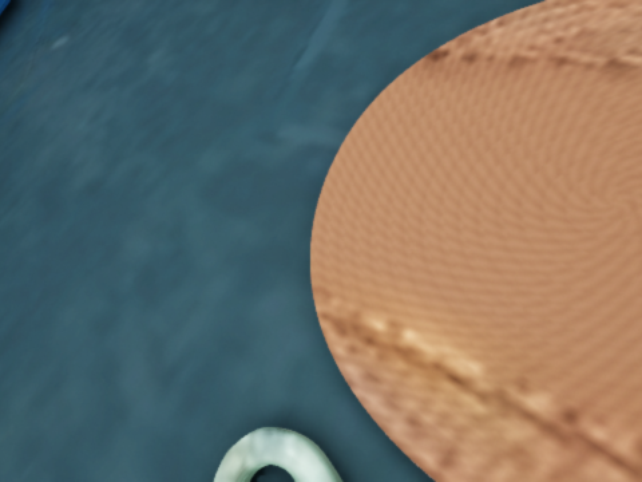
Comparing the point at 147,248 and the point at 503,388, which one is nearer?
the point at 503,388

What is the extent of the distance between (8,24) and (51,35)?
94 mm

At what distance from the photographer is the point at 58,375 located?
0.14 meters

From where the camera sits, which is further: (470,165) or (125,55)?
(125,55)

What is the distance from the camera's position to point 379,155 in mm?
124

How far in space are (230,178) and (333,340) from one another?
0.08 meters

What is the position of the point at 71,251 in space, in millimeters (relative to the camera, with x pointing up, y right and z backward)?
(-4, -110, -163)

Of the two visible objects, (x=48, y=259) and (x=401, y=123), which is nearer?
(x=401, y=123)

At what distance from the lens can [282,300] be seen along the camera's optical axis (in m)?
0.12

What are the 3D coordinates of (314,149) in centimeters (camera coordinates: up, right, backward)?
(3.4, -0.2, -14.1)

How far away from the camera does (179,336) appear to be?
12.5 centimetres

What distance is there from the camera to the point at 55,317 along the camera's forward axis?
14.8cm

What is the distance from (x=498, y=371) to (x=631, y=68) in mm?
92

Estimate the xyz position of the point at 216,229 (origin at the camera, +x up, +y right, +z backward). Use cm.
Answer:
(0.4, -3.9, -14.0)

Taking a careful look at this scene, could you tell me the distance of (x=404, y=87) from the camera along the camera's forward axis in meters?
0.13

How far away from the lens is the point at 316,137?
0.469 feet

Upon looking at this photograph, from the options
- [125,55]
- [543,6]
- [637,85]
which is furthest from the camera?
[125,55]

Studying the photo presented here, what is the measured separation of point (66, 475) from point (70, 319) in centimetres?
5.5

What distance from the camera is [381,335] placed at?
0.10 metres

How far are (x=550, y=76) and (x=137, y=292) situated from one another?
0.15m

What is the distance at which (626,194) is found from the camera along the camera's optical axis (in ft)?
0.31

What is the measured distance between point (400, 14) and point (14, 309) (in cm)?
20.5

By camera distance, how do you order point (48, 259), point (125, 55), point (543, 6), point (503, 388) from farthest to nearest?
point (125, 55), point (48, 259), point (543, 6), point (503, 388)
